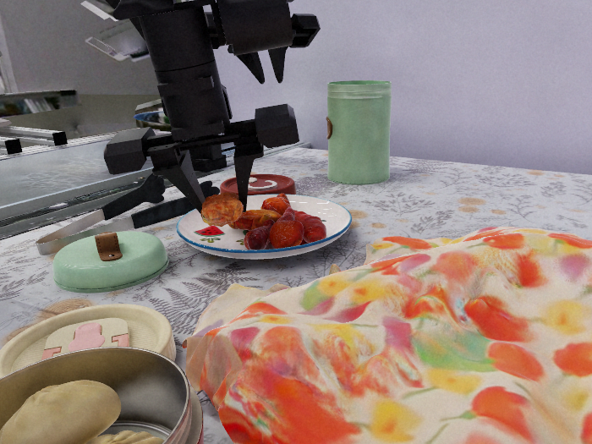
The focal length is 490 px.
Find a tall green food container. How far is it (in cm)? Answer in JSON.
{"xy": [369, 106], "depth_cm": 76.2}
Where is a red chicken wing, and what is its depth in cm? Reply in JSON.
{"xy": [287, 235], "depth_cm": 51.2}
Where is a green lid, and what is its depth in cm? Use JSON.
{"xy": [123, 270], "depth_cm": 46.8}
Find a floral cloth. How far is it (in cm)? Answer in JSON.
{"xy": [478, 354], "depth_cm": 32.3}
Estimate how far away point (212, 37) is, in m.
0.76
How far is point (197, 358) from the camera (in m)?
0.30
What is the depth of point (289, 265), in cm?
51.5
